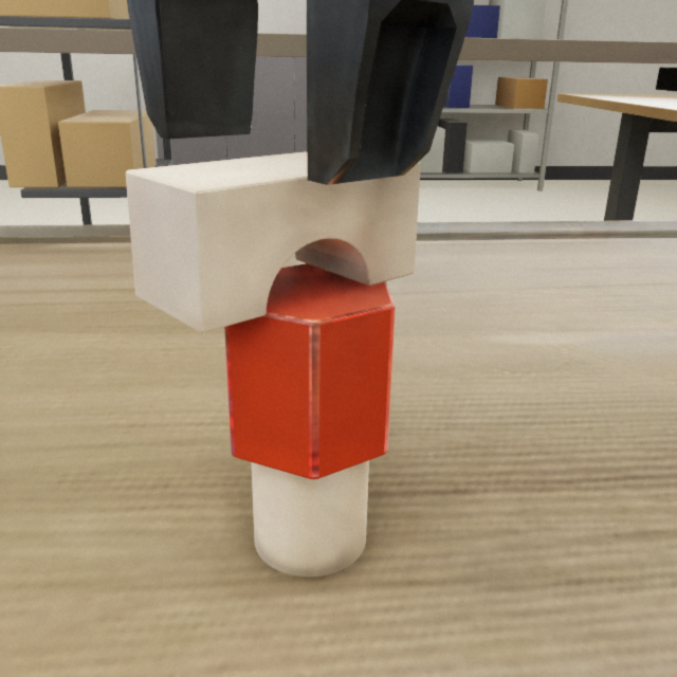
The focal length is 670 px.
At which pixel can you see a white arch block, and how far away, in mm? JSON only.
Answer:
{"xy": [188, 246], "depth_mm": 131}

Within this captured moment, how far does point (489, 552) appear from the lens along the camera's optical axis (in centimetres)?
18.4

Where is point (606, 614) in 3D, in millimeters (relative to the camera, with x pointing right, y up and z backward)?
(65, -67, -164)

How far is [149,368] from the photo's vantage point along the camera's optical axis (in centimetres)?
28.7

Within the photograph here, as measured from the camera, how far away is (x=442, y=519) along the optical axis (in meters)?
0.197

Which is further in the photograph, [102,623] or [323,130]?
[102,623]

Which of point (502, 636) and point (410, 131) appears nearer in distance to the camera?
point (410, 131)

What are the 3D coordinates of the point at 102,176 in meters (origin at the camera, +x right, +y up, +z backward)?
(-0.597, 0.410, -1.703)

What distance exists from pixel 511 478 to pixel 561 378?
0.084 metres

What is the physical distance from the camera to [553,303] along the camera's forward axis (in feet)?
1.220

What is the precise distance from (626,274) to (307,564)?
1.081 feet

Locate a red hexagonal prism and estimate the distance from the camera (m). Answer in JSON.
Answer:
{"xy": [288, 404], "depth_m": 0.153}

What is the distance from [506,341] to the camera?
32.1 centimetres

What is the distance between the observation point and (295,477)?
162mm

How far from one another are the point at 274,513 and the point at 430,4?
0.119 meters

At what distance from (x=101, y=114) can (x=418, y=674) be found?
1938 millimetres

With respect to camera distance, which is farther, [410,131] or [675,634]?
[675,634]

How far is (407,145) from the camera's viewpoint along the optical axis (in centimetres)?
13.3

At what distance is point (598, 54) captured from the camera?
0.434 meters
